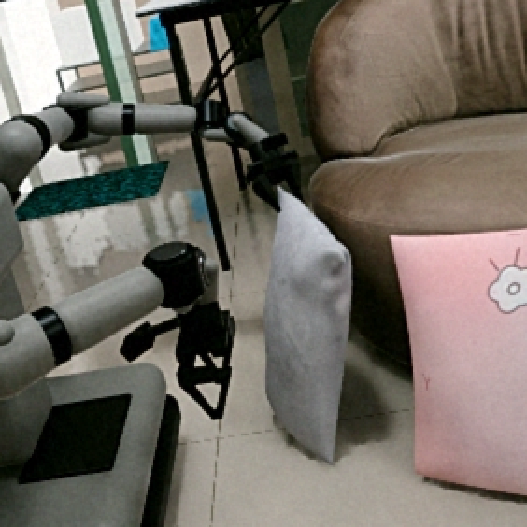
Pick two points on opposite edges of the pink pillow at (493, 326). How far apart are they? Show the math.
Real size ≈ 39.3 cm
Edges: (484, 233), (509, 492)
Apparent size = √((509 - 484)² + (492 - 233)²) = 260 px
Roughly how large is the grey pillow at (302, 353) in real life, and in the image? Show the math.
Real size ≈ 39.6 cm
Edges: (293, 436), (317, 218)
Apparent size = √((317 - 293)² + (436 - 218)²) = 219 px
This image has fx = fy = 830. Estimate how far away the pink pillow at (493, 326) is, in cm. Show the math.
Distance = focal length · real size / apparent size = 830 · 39.3 / 260 = 125.5 cm
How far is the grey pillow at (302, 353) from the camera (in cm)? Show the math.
Distance = focal length · real size / apparent size = 830 · 39.6 / 219 = 150.1 cm
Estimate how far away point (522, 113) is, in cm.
177.8
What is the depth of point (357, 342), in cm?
180.4
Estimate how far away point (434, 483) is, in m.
1.345
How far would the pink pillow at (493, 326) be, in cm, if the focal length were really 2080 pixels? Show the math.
Distance = focal length · real size / apparent size = 2080 · 39.3 / 260 = 314.4 cm
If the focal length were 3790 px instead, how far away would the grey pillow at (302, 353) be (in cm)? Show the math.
Distance = focal length · real size / apparent size = 3790 · 39.6 / 219 = 685.3 cm
